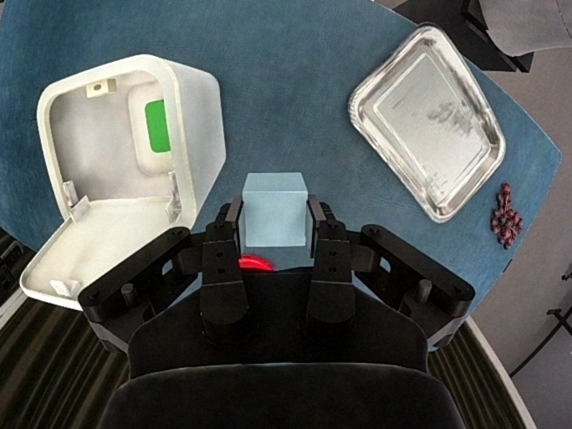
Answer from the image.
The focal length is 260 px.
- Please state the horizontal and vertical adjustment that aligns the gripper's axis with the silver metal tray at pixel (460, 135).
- 28.4 centimetres to the right / 3.1 centimetres up.
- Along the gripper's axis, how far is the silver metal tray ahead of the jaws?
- Around 19.2 centimetres.
